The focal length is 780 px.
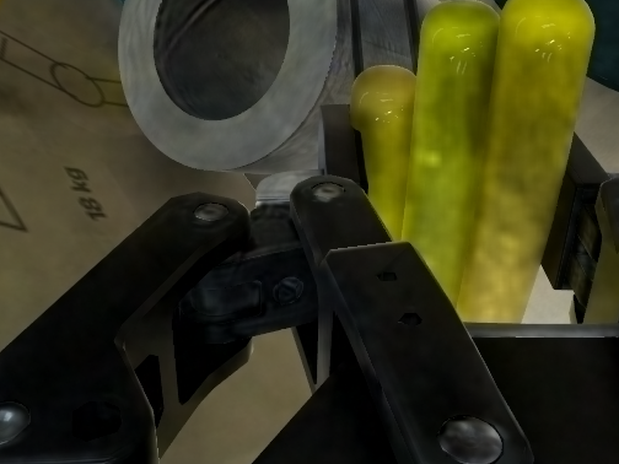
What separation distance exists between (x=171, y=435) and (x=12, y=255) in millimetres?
189

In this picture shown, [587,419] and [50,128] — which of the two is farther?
[50,128]

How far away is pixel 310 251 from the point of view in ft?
0.36

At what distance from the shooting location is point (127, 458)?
3.02 inches

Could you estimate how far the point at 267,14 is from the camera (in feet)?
1.16

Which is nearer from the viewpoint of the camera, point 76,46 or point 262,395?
point 262,395

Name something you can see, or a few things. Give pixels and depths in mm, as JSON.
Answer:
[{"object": "hex key", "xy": [445, 209], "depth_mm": 144}]

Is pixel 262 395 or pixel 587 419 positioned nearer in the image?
pixel 587 419

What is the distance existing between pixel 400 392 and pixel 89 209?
0.898 ft

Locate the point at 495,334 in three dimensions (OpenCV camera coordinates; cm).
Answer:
(2.3, 1.3, 9.9)

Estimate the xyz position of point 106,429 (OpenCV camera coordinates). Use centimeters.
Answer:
(-2.2, 2.1, 8.4)

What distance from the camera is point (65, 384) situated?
8.4 centimetres

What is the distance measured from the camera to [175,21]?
313 mm

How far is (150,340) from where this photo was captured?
9.9 cm

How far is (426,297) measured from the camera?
0.299ft

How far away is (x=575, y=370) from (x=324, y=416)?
0.03m

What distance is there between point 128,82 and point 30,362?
9.46 inches

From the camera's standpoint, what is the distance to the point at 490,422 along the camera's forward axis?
7.5 cm
